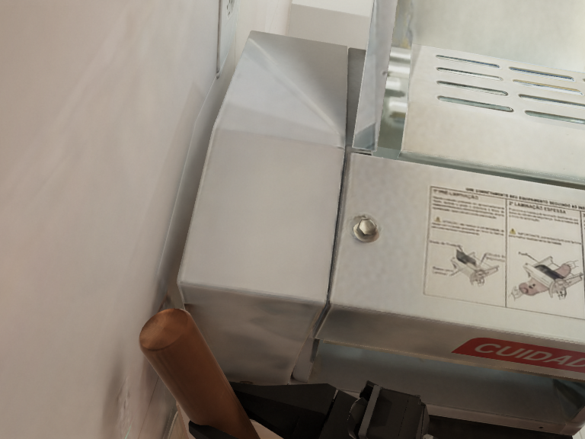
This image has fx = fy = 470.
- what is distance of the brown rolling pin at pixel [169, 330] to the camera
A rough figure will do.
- ~24 cm
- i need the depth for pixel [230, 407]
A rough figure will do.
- ~28 cm
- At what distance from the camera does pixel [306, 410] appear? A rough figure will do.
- ~27 cm
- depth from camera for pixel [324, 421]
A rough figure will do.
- ~29 cm
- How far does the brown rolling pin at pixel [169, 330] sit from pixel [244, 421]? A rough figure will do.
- ~10 cm
